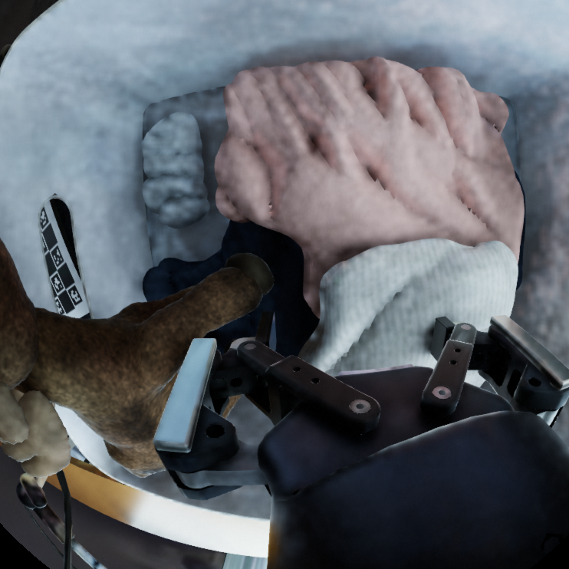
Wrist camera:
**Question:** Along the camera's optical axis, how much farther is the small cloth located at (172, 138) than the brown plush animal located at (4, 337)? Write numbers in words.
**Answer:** eleven centimetres

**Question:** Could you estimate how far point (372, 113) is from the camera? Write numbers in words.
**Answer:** eleven centimetres

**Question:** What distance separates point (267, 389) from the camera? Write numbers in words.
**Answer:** twelve centimetres

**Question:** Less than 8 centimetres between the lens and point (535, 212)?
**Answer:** no

